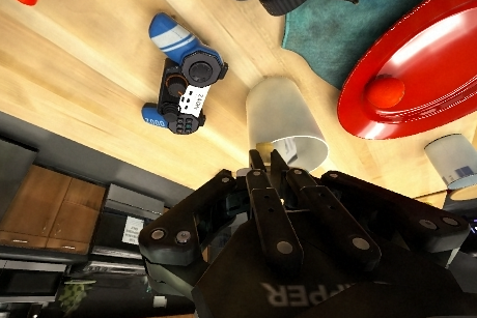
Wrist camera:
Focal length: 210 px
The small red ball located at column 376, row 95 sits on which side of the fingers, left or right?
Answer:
right
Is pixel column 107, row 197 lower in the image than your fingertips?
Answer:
yes
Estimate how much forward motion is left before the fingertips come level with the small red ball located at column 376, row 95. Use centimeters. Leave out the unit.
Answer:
14
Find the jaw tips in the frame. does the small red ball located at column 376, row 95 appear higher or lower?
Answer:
higher
